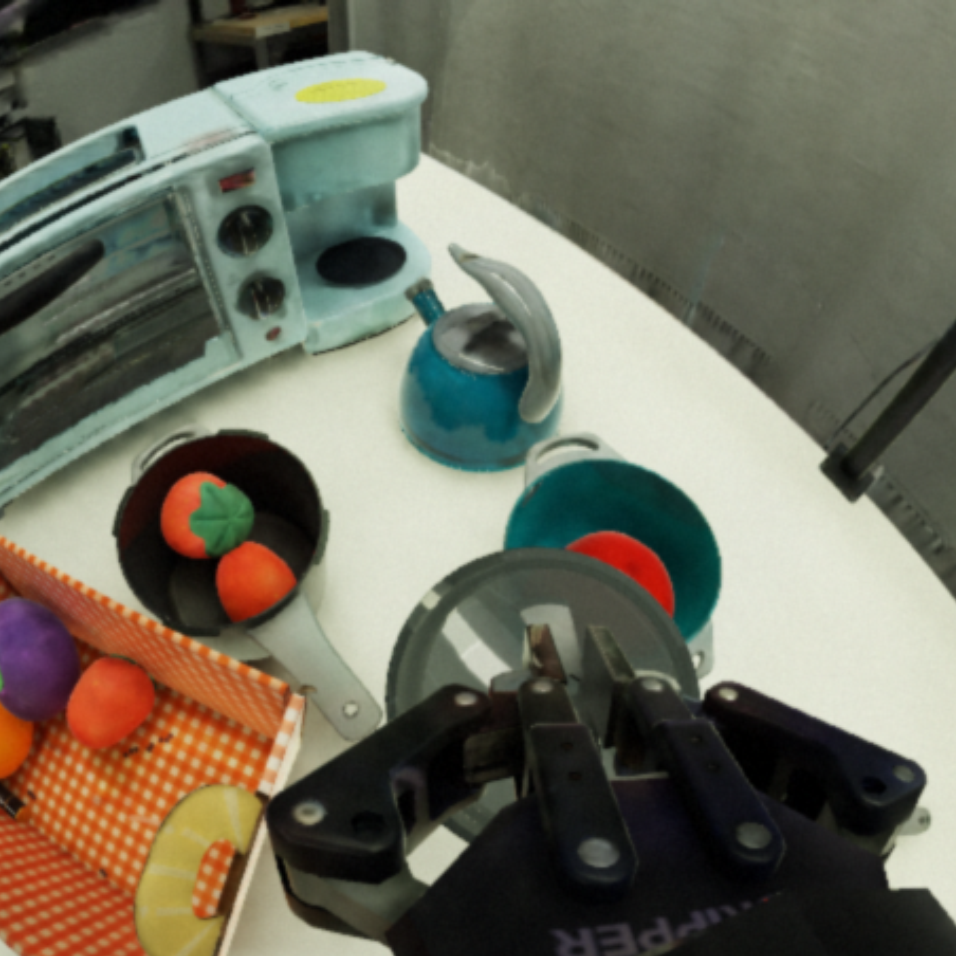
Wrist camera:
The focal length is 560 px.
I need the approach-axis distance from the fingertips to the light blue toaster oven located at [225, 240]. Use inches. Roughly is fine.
7 inches
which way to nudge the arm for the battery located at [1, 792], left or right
left
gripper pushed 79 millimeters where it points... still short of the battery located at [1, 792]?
no
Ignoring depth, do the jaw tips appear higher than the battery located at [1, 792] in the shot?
yes
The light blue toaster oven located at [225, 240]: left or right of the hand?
left
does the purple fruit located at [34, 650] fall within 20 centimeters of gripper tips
no
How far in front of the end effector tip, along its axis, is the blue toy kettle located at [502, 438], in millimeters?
209 millimeters
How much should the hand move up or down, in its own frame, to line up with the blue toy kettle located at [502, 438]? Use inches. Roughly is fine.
2 inches up
